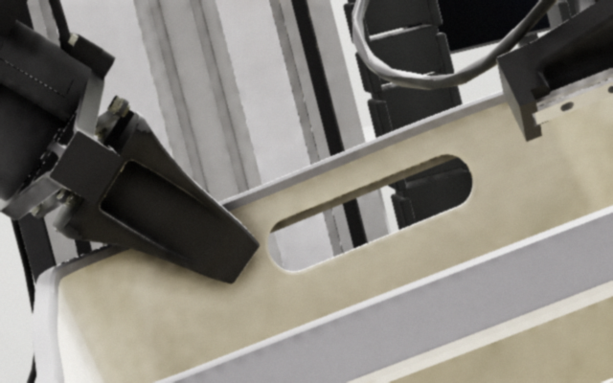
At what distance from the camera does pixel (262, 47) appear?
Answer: Approx. 133.6 centimetres
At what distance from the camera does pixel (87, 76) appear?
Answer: Approx. 94.3 centimetres
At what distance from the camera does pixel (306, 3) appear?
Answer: Approx. 134.2 centimetres
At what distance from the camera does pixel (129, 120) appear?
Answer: Approx. 97.2 centimetres
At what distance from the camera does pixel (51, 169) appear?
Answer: Approx. 91.4 centimetres
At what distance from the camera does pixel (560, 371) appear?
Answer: Approx. 98.2 centimetres
